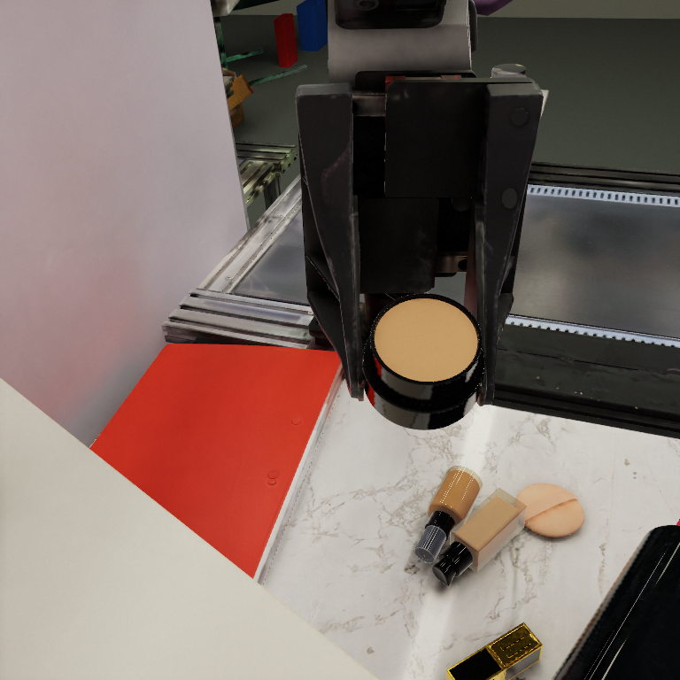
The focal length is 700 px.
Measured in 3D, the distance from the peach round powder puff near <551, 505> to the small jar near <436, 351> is forty-six centimetres.
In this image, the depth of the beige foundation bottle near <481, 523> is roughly sixty-two centimetres.
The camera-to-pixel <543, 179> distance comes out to one hundred twenty centimetres.
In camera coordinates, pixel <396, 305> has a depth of twenty-six centimetres.
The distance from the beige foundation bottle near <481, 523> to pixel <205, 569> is forty-three centimetres.
